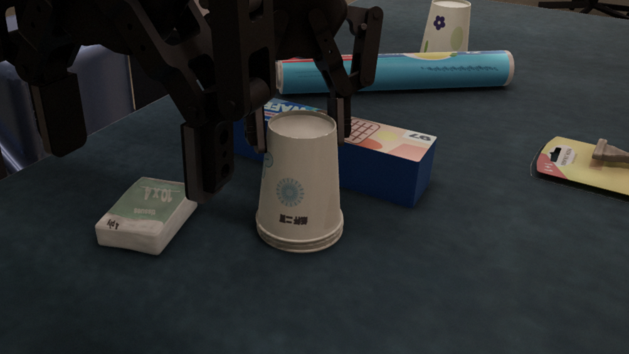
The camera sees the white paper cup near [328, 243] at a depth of 0.483 m.
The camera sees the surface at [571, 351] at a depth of 0.398 m.
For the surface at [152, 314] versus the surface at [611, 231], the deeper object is the surface at [611, 231].
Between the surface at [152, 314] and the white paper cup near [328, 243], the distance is 0.150 m.
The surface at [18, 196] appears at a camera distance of 0.529 m.
